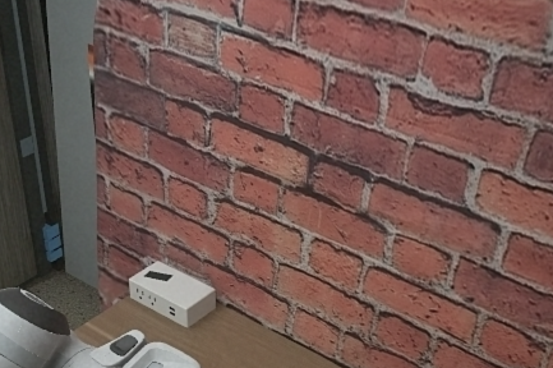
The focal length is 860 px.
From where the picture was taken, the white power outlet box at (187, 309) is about 4.7 ft away.
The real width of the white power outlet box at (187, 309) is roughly 0.3 ft.
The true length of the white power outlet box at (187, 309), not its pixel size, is 0.5 ft.
